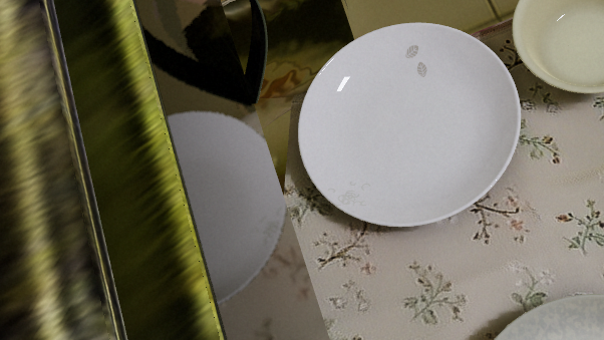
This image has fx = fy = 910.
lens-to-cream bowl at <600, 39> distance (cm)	69.0
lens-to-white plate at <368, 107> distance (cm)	71.8
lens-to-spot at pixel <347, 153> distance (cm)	70.6
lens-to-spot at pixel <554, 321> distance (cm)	60.4
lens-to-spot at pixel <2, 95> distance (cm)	36.3
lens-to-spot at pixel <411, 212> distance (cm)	66.5
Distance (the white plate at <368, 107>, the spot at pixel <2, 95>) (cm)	39.5
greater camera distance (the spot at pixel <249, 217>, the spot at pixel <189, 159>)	spot at pixel <249, 217>
